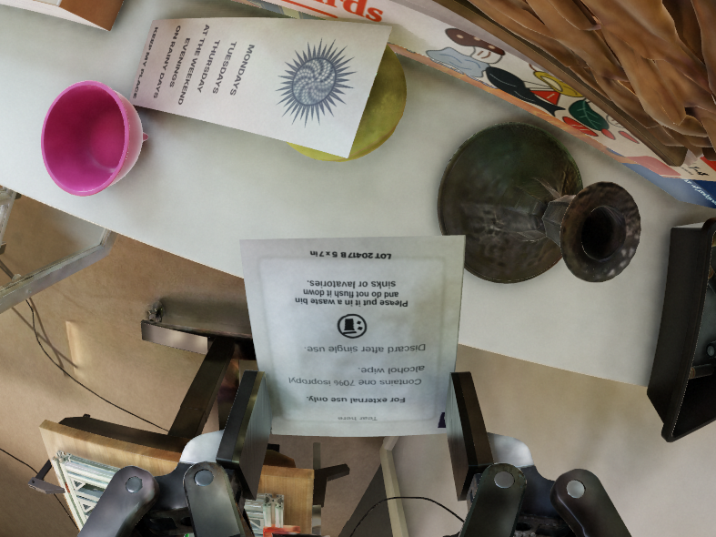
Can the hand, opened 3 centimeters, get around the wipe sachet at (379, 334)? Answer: no
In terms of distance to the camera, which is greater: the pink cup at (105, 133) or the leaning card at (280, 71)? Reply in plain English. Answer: My answer is the pink cup.
